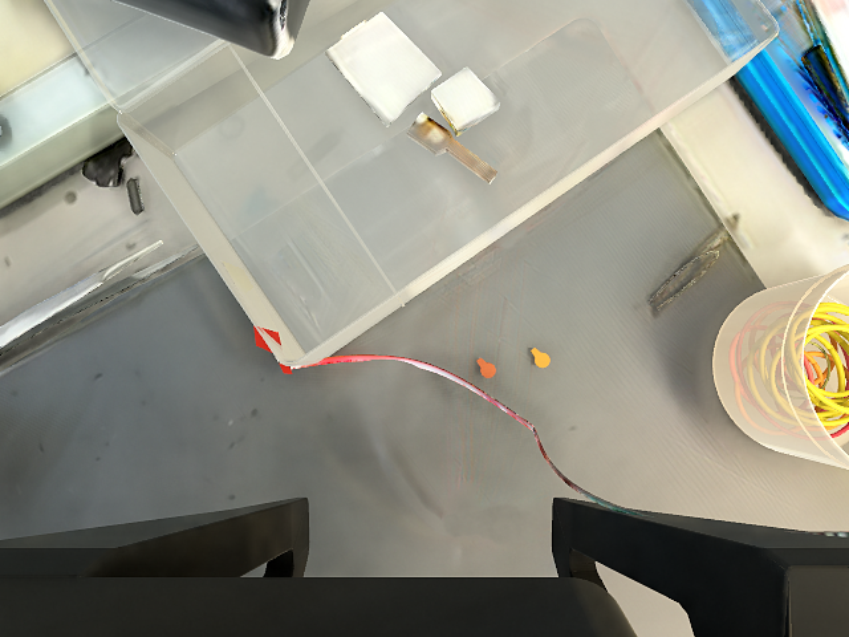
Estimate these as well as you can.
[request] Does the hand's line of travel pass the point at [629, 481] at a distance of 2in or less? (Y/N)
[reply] N.
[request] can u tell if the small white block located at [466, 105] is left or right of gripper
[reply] Right.
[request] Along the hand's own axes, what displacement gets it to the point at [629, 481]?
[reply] Right by 2.9in, down by 0.6in, forward by 2.3in.
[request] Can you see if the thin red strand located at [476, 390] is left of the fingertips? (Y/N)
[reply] N.
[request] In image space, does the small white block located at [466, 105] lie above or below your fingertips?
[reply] Above.
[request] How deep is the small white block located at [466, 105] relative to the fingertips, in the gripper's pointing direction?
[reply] 2.9in.
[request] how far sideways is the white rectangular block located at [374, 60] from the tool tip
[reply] Left by 0.8in.
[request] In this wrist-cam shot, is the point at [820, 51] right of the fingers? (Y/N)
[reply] Y.
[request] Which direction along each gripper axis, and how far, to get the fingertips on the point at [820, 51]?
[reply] Right by 6.0in, up by 5.8in, forward by 3.2in.
